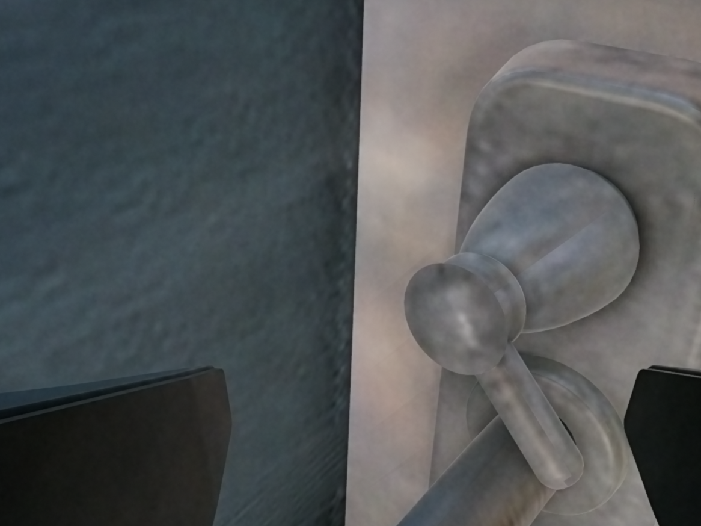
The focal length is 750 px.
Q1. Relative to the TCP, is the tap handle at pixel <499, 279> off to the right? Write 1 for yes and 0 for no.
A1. 1

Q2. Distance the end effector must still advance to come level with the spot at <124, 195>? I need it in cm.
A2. 5.0 cm

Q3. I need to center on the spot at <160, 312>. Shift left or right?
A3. left

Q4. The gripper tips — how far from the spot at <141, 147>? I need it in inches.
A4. 3.0 in

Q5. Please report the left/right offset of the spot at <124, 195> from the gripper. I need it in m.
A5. left: 0.055 m

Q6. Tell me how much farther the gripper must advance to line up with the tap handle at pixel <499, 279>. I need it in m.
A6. 0.016 m

